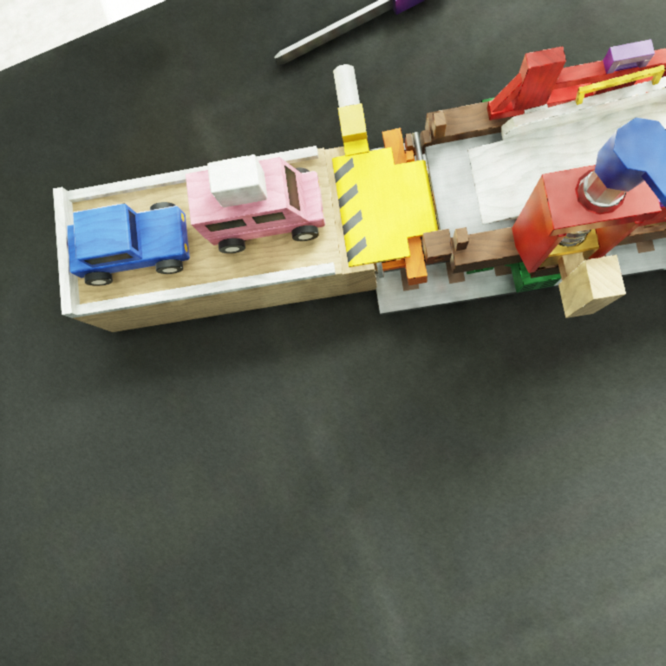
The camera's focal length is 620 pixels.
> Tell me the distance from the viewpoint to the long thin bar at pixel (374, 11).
around 42.1 cm
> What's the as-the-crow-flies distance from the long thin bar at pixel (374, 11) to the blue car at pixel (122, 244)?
around 23.9 cm
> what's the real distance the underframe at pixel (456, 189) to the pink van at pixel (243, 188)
around 12.4 cm
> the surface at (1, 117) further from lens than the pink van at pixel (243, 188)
yes
